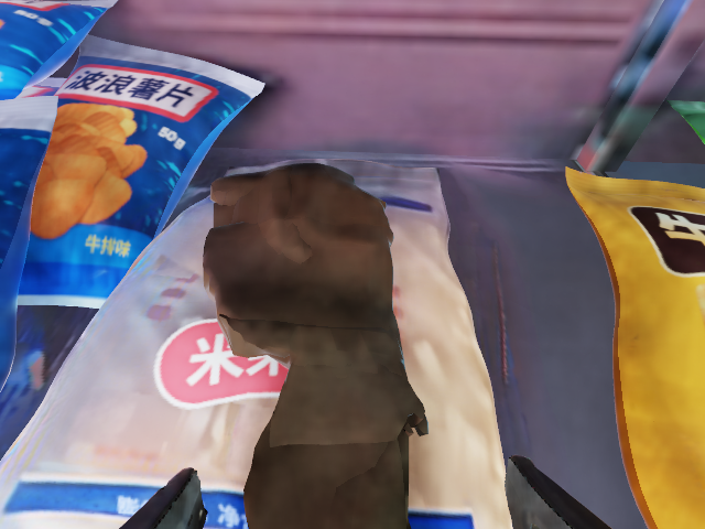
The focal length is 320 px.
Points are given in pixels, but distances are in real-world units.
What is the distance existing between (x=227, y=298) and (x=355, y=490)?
0.075 m

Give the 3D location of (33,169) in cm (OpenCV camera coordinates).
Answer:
(-16.3, -4.9, 16.5)

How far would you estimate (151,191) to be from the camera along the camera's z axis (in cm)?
20.2

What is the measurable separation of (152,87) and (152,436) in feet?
0.755

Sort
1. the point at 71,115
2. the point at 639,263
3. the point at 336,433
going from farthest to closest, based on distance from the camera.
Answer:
the point at 71,115
the point at 639,263
the point at 336,433

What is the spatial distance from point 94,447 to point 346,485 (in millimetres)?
91

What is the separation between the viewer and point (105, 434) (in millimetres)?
114

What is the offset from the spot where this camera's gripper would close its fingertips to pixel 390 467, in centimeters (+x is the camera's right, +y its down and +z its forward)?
(0.9, -0.6, -0.4)

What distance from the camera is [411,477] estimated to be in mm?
106

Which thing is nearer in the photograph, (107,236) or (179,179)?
(107,236)

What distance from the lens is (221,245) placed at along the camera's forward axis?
5.59 inches

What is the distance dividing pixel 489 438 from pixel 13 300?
0.223 m

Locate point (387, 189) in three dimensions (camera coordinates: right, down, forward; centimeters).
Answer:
(2.5, -5.4, 23.0)

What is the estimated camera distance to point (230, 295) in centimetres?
12.0

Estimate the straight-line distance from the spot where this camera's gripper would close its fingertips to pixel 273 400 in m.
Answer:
0.042

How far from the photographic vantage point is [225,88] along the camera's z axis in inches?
9.90

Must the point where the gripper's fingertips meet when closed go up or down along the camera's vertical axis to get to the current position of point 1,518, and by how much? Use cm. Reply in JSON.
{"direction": "down", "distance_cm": 2.3}

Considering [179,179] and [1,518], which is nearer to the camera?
[1,518]

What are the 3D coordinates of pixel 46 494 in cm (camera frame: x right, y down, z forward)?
(-10.0, 7.5, 10.6)

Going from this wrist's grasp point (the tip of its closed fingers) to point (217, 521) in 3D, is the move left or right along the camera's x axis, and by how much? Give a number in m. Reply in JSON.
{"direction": "left", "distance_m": 0.042}

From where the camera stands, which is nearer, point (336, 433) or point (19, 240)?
point (336, 433)

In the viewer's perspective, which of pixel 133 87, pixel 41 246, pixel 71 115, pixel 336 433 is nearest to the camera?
pixel 336 433

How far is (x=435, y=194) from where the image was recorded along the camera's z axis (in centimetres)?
23.3

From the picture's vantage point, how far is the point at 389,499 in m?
0.082

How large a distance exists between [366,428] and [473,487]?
50 mm

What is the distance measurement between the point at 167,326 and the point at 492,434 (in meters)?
0.141

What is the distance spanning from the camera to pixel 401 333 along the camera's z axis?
0.139 metres
